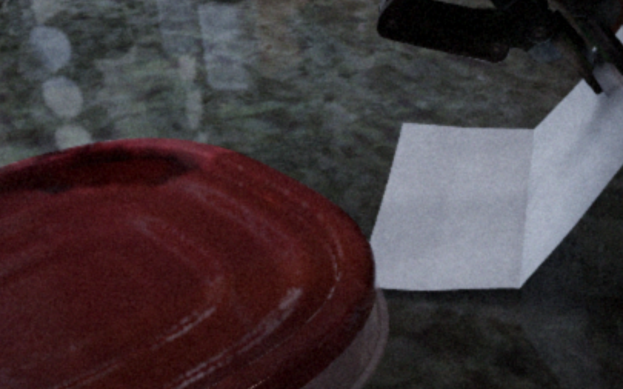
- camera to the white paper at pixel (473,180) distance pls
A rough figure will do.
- 46 centimeters
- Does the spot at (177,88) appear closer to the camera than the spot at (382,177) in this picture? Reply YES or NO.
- NO
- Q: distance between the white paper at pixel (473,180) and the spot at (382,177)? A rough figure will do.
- 5 centimeters
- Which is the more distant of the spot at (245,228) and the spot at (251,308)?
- the spot at (245,228)
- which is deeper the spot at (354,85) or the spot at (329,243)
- the spot at (354,85)
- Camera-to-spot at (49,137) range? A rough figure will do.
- 57 centimeters
